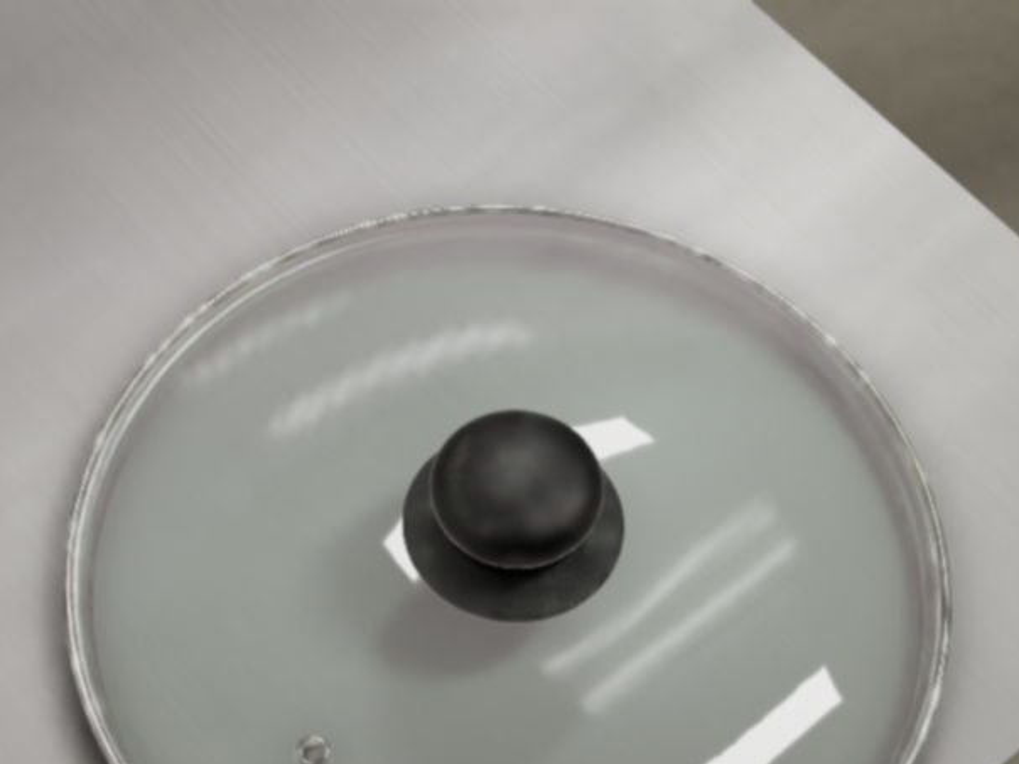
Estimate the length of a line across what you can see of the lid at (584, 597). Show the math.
Actual size ≈ 24.6 cm
Edge pixels: (62, 597), (951, 597)
Size in pixels = 951 - 62 = 889 px
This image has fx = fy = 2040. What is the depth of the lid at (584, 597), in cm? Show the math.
Depth = focal length * actual size / size in pixels = 2040 * 24.6 / 889 = 56.4 cm
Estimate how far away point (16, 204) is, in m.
0.630
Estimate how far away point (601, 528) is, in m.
0.547
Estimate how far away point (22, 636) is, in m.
0.564
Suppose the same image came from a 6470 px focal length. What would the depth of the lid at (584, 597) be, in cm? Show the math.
Depth = focal length * actual size / size in pixels = 6470 * 24.6 / 889 = 179.0 cm
